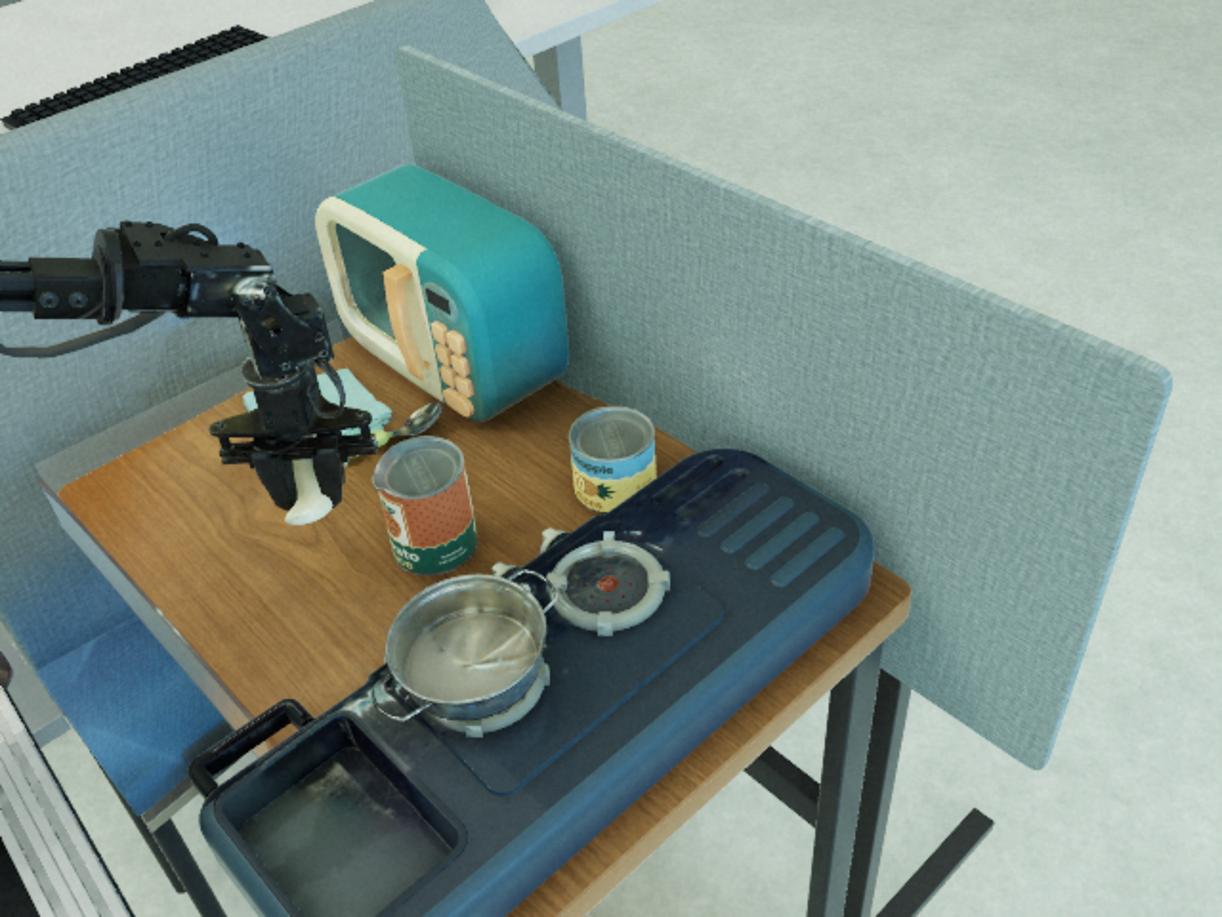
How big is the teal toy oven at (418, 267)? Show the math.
Physical size: about 25.5 cm
Edge pixels: (321, 202), (567, 366)
Size in pixels = sqrt((567 - 321)^2 + (366 - 202)^2) = 296 px
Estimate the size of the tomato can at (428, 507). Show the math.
Physical size: about 10.5 cm
Edge pixels: (409, 439), (448, 573)
Size in pixels = sqrt((448 - 409)^2 + (573 - 439)^2) = 140 px
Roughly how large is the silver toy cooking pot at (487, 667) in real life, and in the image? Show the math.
Physical size: about 9.9 cm
Edge pixels: (385, 644), (544, 644)
Size in pixels = 544 - 385 = 159 px
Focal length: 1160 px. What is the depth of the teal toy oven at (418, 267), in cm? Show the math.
Depth = focal length * physical size / size in pixels = 1160 * 25.5 / 296 = 99.9 cm
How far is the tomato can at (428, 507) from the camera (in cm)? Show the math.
Depth = focal length * physical size / size in pixels = 1160 * 10.5 / 140 = 87.0 cm
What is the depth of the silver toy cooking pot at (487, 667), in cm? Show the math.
Depth = focal length * physical size / size in pixels = 1160 * 9.9 / 159 = 72.2 cm
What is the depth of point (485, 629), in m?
0.754
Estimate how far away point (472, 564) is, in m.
0.883
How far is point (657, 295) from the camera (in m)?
0.907
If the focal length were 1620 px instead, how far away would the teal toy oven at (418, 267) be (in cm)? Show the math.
Depth = focal length * physical size / size in pixels = 1620 * 25.5 / 296 = 139.6 cm
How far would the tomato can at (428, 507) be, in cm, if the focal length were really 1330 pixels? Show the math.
Depth = focal length * physical size / size in pixels = 1330 * 10.5 / 140 = 99.8 cm
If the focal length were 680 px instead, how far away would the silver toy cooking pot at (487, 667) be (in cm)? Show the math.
Depth = focal length * physical size / size in pixels = 680 * 9.9 / 159 = 42.3 cm
